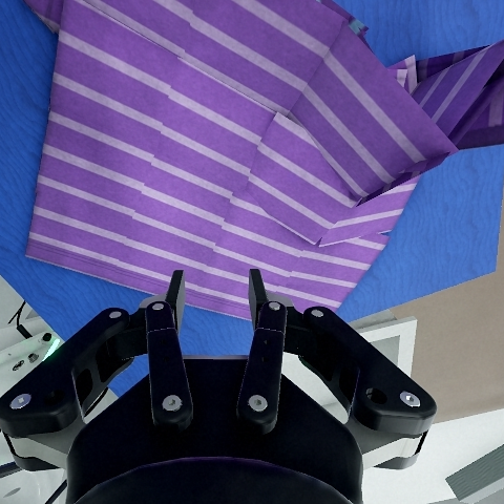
- alignment move for the point at <463, 201>?
A) right 24 cm, up 2 cm
B) left 24 cm, up 2 cm
- A)
- if the hand moves 7 cm straight ahead, does it still fall short of the point at <267, 258>
A) Yes
B) No
- A)
- how much to move the arm left or right and up or down so it lines up with the point at <381, 171>
A) left 11 cm, up 6 cm
B) right 11 cm, up 6 cm
C) right 11 cm, down 6 cm
D) left 11 cm, down 6 cm
- B)
- From the tips of the fingers, how far forward along the approach axis is the point at <463, 201>?
A) 13 cm
B) 21 cm
- A)
- How far away along the pointing direction is the point at <381, 171> from the gripper fingertips?
A) 2 cm
B) 4 cm
- B)
